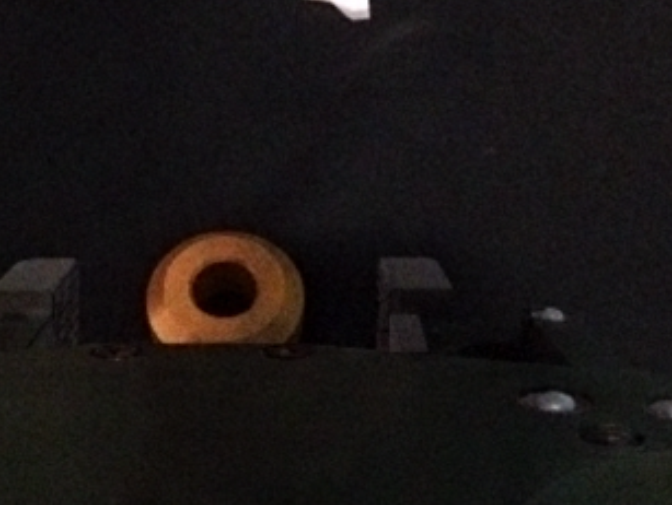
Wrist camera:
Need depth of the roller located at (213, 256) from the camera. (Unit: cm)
approx. 19.2cm
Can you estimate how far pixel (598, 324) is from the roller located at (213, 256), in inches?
approx. 2.6in
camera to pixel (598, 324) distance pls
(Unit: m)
approx. 0.204m
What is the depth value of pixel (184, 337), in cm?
approx. 18.5cm
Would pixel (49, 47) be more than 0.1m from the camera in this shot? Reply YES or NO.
YES
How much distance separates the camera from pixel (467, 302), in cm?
approx. 20.4cm
